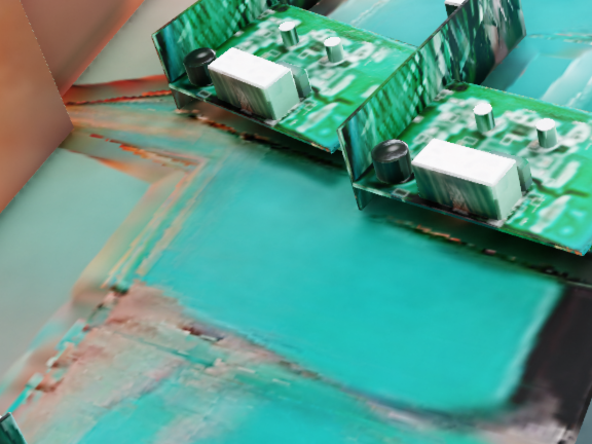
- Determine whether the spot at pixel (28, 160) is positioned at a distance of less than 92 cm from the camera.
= yep
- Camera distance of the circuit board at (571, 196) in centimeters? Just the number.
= 43.8
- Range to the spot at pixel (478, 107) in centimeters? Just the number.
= 47.1
